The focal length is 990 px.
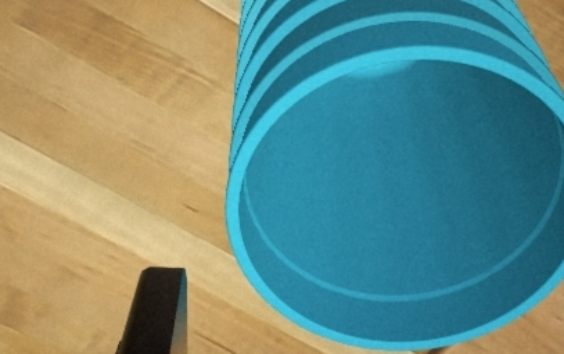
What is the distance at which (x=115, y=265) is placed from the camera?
0.49 m

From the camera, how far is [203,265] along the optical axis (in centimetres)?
48.8

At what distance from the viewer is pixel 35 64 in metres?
0.43

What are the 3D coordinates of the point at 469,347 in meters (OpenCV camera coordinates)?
(0.097, 0.088, 0.518)

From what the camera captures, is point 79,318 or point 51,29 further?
point 79,318

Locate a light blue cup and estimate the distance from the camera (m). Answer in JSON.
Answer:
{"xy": [363, 179], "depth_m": 0.270}

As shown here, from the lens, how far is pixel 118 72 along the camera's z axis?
1.409 ft

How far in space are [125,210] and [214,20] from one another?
108mm

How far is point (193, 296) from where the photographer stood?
499 millimetres

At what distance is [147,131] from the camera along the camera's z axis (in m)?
0.45

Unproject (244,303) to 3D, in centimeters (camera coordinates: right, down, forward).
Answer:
(-1.9, 6.4, 50.1)

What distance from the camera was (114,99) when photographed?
0.44m

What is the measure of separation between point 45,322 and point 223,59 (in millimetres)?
180

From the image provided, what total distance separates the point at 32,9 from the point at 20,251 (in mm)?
131

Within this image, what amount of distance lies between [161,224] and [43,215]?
0.186 feet

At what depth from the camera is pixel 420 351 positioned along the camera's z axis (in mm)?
519

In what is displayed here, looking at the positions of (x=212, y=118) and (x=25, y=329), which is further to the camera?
(x=25, y=329)

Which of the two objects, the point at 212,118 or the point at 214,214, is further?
the point at 214,214
